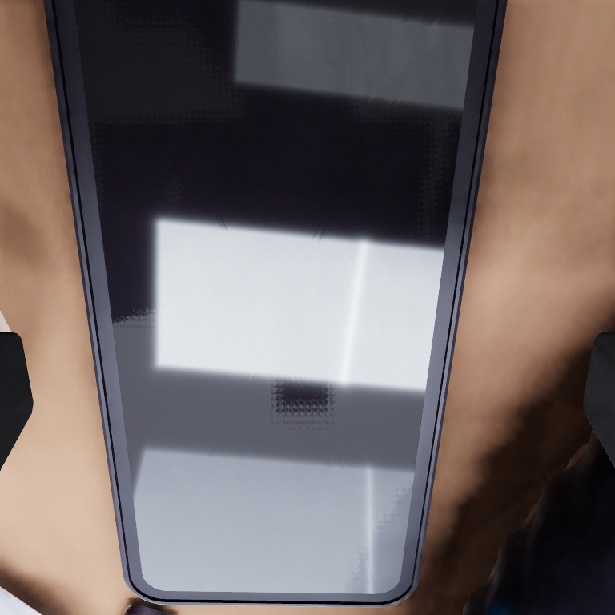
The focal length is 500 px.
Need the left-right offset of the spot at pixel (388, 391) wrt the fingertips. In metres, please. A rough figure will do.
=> Right: 0.02 m
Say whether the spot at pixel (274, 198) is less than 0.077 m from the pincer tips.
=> Yes
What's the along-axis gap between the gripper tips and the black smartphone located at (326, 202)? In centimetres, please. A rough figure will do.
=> 2 cm
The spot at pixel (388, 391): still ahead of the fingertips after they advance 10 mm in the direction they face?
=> Yes
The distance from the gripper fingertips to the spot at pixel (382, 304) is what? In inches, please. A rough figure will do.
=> 1 in
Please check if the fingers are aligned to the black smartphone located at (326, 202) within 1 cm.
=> No
